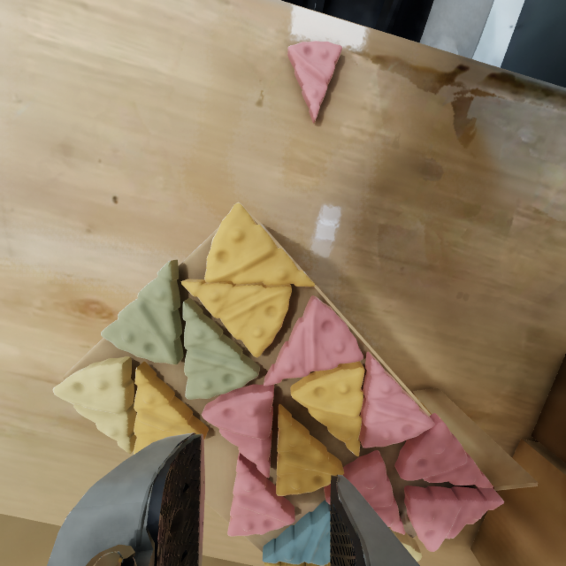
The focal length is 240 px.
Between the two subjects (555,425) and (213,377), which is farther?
(555,425)

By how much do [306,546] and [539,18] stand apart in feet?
4.460

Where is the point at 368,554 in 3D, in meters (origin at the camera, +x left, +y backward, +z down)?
(-0.021, -0.059, 0.066)

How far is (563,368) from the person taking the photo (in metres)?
0.216

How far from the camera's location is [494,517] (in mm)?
237

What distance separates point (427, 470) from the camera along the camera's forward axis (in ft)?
0.410

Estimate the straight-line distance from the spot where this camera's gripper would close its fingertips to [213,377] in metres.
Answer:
0.049

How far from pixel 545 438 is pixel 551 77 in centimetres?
94.8

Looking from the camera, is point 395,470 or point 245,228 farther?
point 395,470

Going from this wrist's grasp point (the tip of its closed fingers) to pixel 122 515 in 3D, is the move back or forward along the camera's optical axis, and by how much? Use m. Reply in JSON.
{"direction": "back", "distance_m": 0.042}

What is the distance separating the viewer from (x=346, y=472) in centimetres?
13.0

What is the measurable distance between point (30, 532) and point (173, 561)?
1.093 feet

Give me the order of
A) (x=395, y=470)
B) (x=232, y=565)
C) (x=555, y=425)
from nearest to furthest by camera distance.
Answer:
(x=395, y=470), (x=555, y=425), (x=232, y=565)

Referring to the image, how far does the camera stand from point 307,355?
11.4 cm

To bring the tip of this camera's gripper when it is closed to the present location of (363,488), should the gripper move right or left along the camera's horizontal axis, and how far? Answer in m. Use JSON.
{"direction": "right", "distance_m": 0.048}

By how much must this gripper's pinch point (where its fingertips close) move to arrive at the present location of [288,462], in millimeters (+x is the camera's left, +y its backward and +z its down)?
(-8, -29, 12)

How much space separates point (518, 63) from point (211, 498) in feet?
4.265

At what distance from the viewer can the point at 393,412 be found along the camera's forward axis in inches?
4.64

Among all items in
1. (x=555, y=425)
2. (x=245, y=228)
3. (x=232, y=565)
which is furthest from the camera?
(x=232, y=565)

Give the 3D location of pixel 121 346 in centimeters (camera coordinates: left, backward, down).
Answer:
(7.5, -11.3, 2.9)

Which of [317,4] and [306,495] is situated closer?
[306,495]

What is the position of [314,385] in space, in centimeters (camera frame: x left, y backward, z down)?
(-1.5, -11.7, 4.9)

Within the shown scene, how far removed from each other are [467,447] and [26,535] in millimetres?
407

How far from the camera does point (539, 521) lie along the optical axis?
0.203 meters

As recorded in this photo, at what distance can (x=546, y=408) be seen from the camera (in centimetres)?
22.3

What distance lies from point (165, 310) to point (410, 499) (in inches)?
6.35

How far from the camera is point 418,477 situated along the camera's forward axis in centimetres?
12.5
